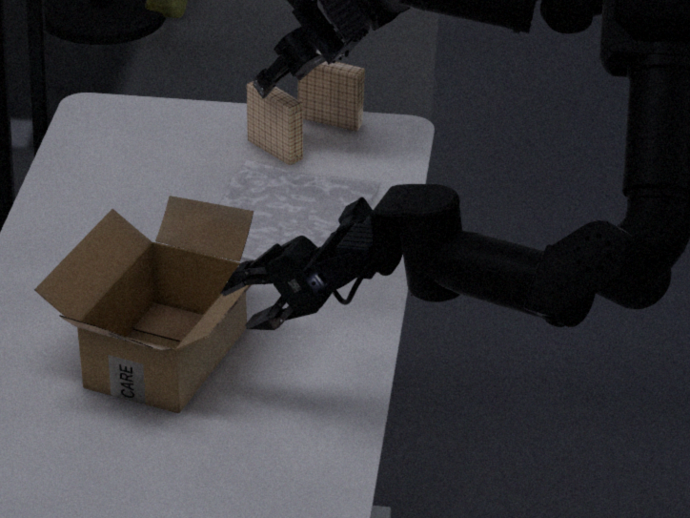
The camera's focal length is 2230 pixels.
less depth (the brown cardboard box located at 151,324 vs pixel 633,515) ... brown cardboard box located at 151,324
farther from camera (pixel 202,151 vs pixel 364,242) ... pixel 202,151
pixel 202,151 ↔ pixel 416,300 distance (cm) ... 118
